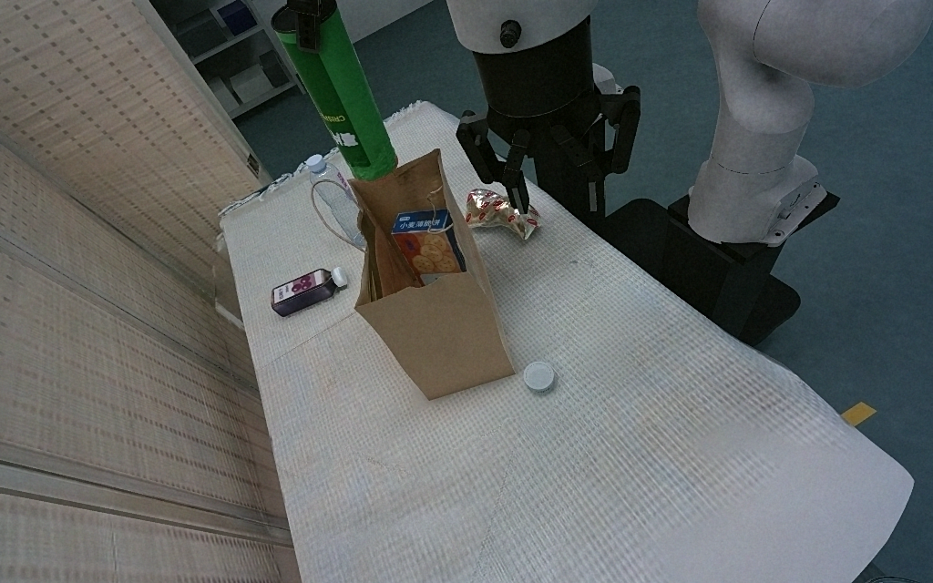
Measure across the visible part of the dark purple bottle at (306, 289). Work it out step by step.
Actual size ≈ 13.9 cm
Endpoints: (271, 305), (332, 279)
Size in the image = √((332 − 271)² + (305 − 279)²) = 66 px
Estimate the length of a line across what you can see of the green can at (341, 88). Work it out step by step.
Actual size ≈ 6.5 cm
Endpoints: (312, 100), (366, 79)
Size in the image = √((366 − 312)² + (100 − 79)²) = 58 px
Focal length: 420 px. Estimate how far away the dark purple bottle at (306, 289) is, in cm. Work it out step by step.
Depth = focal length × actual size / size in the image = 420 × 13.9 / 66 = 88.5 cm
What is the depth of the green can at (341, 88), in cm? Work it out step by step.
Depth = focal length × actual size / size in the image = 420 × 6.5 / 58 = 47.1 cm
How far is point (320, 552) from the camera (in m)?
0.608
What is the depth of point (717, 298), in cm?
79.0
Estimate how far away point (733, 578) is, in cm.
47.3
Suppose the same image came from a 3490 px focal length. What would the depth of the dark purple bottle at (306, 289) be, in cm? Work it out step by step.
Depth = focal length × actual size / size in the image = 3490 × 13.9 / 66 = 735.0 cm
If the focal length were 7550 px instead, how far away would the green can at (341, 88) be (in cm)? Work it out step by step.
Depth = focal length × actual size / size in the image = 7550 × 6.5 / 58 = 846.1 cm
